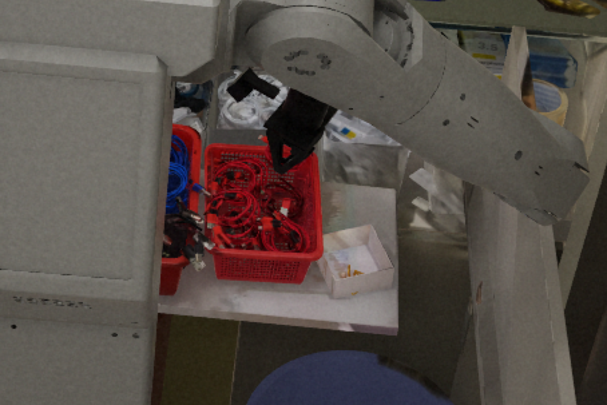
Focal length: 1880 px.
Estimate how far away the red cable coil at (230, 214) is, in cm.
261.7
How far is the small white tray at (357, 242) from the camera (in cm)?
261.6
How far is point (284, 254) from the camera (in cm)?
251.6
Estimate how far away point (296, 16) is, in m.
1.70
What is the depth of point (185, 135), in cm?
265.2
